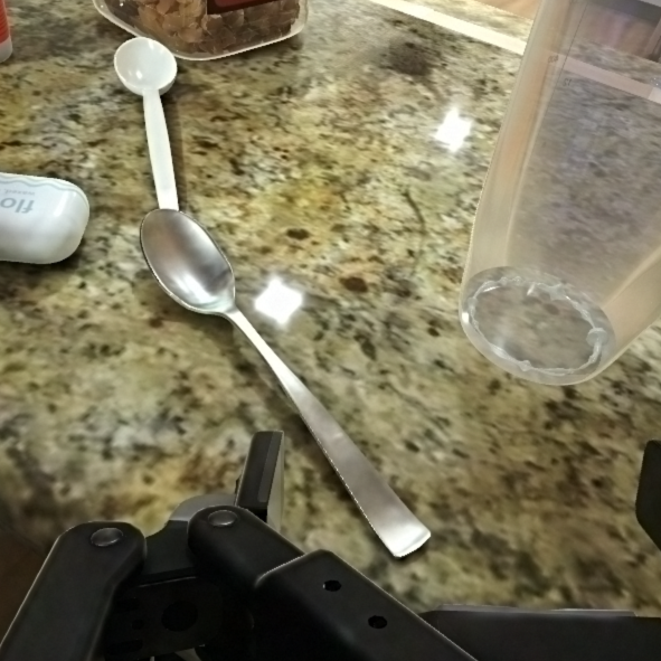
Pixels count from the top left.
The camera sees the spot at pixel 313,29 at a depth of 19.3 inches.
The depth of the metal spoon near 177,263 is 10.8 inches.
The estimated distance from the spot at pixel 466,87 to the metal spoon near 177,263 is 11.2 inches.
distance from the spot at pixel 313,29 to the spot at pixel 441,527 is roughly 16.0 inches
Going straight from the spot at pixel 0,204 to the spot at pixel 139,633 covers 8.1 inches.
